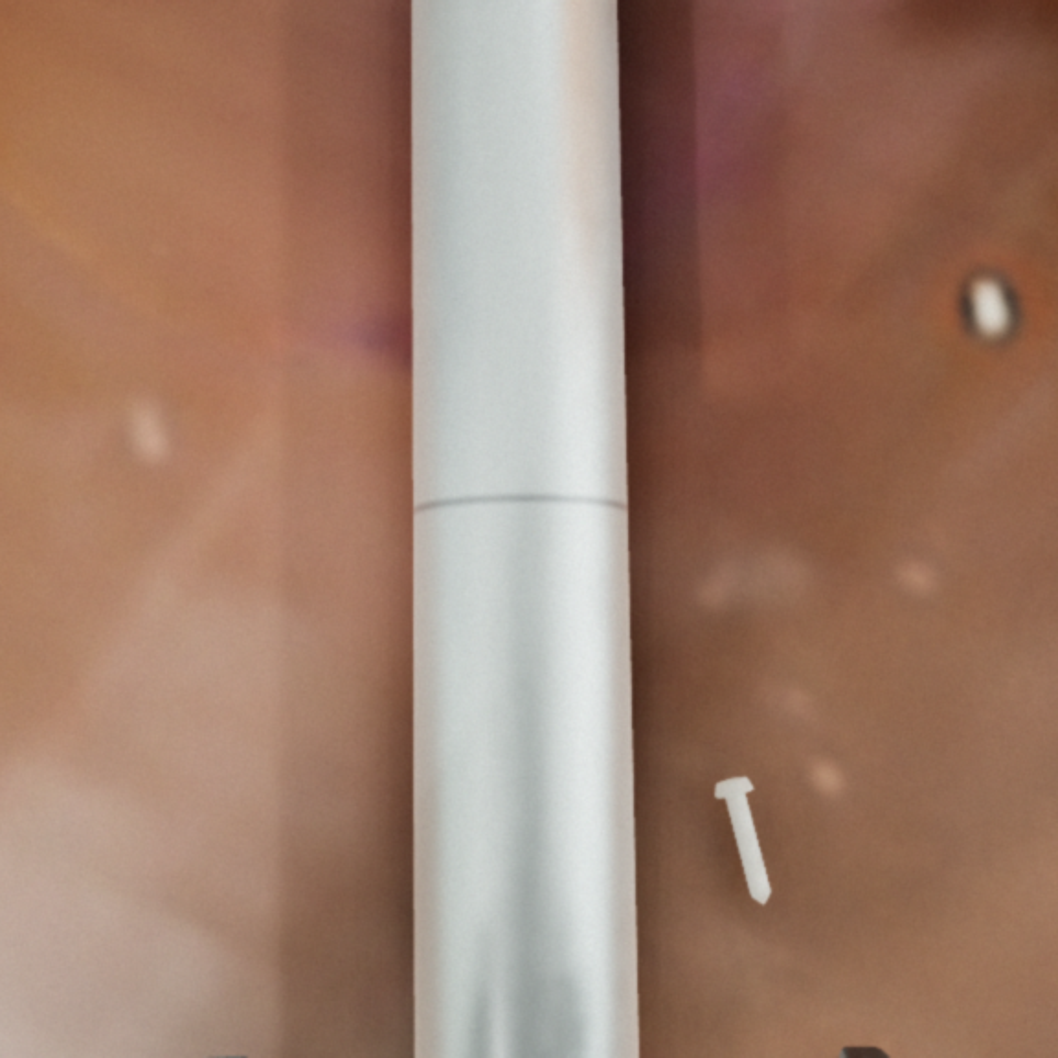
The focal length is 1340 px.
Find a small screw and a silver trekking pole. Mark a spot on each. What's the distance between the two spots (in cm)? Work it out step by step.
Small screw: at (755, 871), depth: about 12.3 cm
Silver trekking pole: at (548, 232), depth: about 11.0 cm
Offset in the image plane: about 5.9 cm
Depth offset = 12.3 - 11.0 = 1.3 cm
Straight-line distance = sqrt(offset in the image plane^2 + depth offset^2) = sqrt(5.9^2 + 1.3^2) = 6.0 cm
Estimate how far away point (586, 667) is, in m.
0.107
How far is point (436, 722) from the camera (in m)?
0.108
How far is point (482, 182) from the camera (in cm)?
11.1
